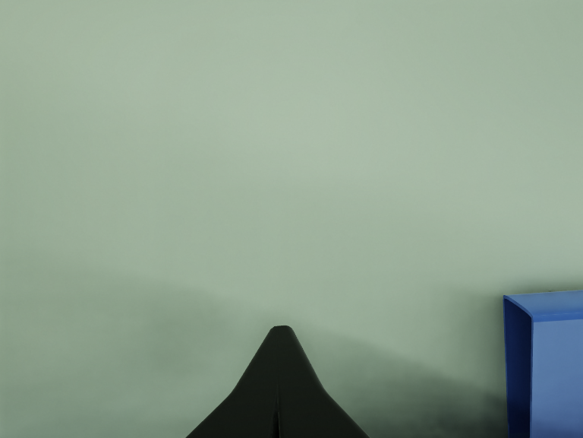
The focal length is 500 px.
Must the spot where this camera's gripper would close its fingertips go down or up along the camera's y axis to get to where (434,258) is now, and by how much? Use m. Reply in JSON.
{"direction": "up", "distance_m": 0.019}

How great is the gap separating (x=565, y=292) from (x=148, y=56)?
0.405 feet

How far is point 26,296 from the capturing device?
0.133m

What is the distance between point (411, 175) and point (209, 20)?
66 millimetres

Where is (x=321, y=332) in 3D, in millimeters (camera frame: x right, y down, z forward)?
(8, 30, 134)

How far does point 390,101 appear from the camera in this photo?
0.422 feet

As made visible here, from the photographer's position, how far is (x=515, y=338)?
132 millimetres

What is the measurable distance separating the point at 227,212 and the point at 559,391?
92 mm

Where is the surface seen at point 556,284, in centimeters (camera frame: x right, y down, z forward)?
(7.0, 1.7, 13.2)

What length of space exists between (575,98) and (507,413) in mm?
85

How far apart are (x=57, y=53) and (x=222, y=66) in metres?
0.043

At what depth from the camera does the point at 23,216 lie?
13.2 cm

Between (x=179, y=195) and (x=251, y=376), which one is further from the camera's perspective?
(x=179, y=195)

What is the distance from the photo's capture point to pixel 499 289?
0.434 ft

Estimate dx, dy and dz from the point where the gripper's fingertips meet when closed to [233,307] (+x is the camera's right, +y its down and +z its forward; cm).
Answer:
(-1.3, -0.6, 1.7)

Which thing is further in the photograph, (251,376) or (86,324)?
(86,324)

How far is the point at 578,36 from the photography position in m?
0.127

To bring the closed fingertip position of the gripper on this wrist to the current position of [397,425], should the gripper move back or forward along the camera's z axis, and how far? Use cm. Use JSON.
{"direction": "forward", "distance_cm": 1.9}

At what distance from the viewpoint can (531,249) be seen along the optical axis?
0.131 meters

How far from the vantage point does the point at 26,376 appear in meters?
0.135

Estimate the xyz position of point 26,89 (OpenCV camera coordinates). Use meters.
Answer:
(-0.069, -0.034, 0.129)

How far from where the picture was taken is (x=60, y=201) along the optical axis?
131mm

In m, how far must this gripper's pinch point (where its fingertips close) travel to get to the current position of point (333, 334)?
0.022

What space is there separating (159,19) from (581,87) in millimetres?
110
